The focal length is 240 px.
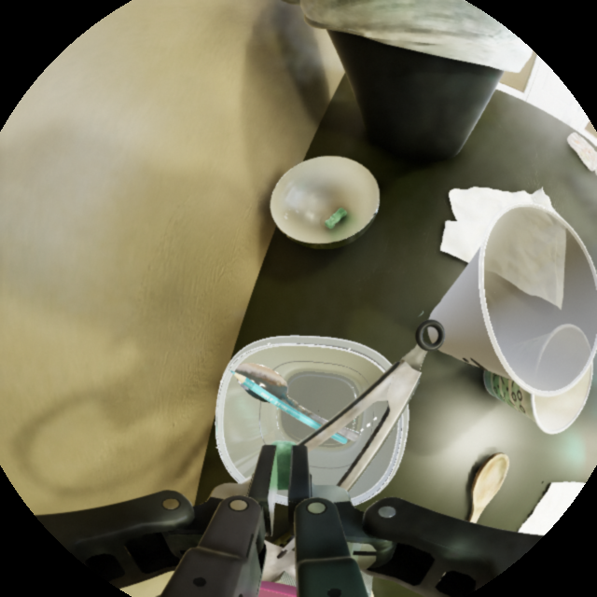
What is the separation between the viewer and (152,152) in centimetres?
11.8

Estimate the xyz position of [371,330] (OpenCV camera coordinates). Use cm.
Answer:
(8.2, 3.6, 25.3)

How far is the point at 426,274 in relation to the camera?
247mm

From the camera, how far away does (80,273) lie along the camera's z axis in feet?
0.322

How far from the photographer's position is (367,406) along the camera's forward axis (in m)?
0.144

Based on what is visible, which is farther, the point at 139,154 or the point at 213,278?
the point at 213,278

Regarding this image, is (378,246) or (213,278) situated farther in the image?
(378,246)

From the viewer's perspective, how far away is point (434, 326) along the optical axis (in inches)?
5.86

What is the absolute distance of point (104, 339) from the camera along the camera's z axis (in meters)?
0.123

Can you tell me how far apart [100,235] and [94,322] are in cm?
5.6

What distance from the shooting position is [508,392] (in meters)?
0.139

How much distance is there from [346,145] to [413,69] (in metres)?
0.194

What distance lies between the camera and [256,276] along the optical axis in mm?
305

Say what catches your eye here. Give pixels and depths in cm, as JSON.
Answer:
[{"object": "wooden spoon", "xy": [486, 486], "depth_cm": 15.6}, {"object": "tall translucent plastic cup", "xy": [507, 337], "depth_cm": 14.5}, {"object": "teal pencil", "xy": [242, 378], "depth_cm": 19.2}, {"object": "small bowl", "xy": [294, 210], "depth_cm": 28.8}]

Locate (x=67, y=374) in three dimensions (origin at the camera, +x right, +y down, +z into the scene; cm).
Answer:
(-15.0, 4.9, 9.4)

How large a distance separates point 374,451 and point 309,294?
7.46 inches

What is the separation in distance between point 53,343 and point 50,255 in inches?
2.08

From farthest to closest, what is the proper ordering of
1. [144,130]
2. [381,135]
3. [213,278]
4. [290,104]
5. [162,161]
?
[381,135]
[290,104]
[213,278]
[162,161]
[144,130]
